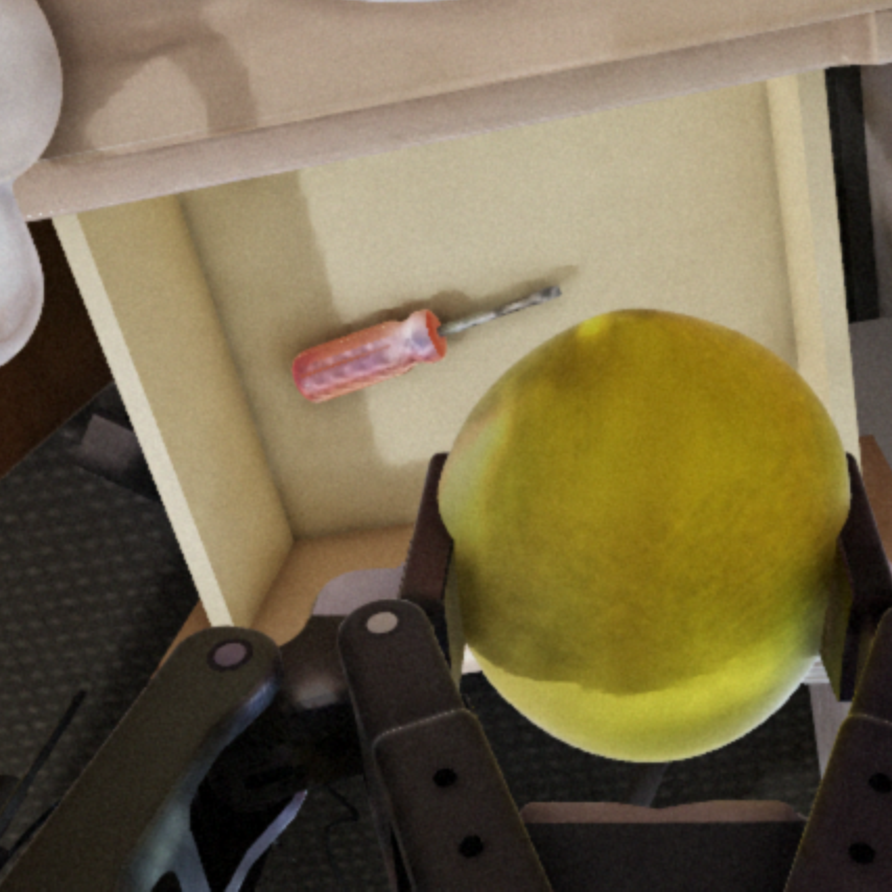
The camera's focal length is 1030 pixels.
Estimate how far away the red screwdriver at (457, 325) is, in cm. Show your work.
Actual size: about 14.8 cm
Opposite edges: (294, 382), (561, 290)
Size in the image = sqrt((561 - 294)^2 + (382 - 290)^2) = 282 px
Distance = focal length * actual size / size in the image = 1030 * 14.8 / 282 = 54.1 cm
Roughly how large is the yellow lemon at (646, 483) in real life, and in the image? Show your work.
Actual size: about 6.9 cm
Opposite edges: (590, 751), (682, 313)
Size in the image = sqrt((682 - 590)^2 + (751 - 313)^2) = 448 px
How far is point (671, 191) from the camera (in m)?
0.53
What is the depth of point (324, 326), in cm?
55.6
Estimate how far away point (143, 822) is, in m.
0.11
